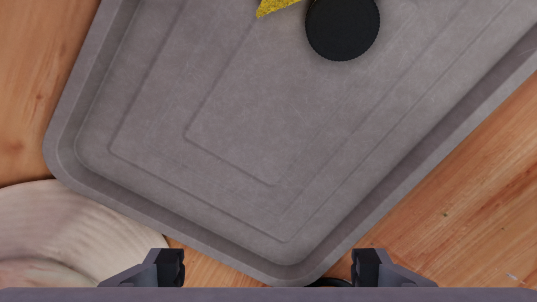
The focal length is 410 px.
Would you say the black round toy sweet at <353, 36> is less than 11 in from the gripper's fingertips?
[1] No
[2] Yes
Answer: 2
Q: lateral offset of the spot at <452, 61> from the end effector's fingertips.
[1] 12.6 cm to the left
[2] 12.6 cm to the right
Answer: 2
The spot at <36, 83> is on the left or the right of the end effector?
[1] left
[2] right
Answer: 1
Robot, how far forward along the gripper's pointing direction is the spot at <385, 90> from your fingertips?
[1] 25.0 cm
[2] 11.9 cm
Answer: 2
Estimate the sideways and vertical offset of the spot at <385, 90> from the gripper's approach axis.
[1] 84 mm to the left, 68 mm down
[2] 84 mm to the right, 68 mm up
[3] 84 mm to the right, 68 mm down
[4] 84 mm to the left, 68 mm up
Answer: 2
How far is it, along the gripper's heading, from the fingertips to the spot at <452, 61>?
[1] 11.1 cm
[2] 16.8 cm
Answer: 1
